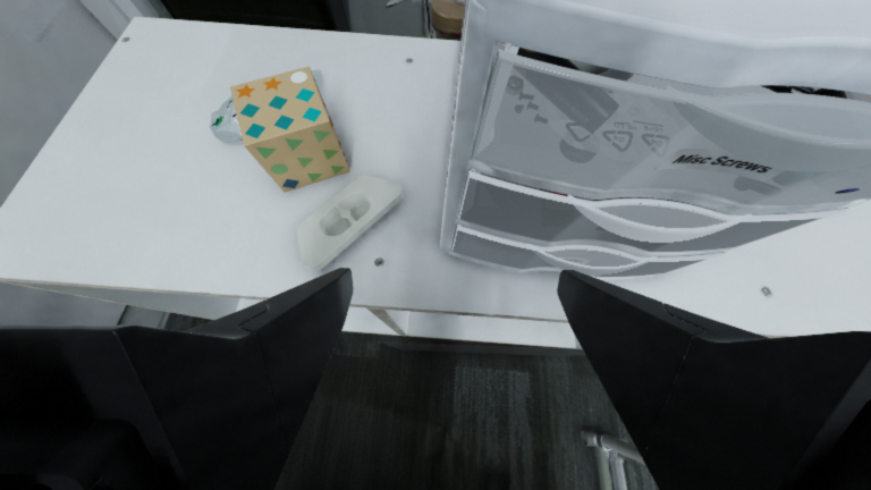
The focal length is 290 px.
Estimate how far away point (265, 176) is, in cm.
24.7
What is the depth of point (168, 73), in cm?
28.8
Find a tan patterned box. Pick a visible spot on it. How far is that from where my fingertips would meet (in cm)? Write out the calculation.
Where the fingertips would meet: pixel (455, 282), depth: about 11.1 cm
Tan patterned box: pixel (265, 112), depth: about 19.7 cm
Ahead = object depth - fingertip depth = 19.7 - 11.1 = 8.6 cm
Right of the fingertips: about -12.4 cm
Down from the fingertips: about -10.5 cm
Straight-line distance = sqrt(ahead^2 + right^2 + down^2) = sqrt(8.6^2 + (-12.4)^2 + (-10.5)^2) = 18.4 cm
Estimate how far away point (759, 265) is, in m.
0.230
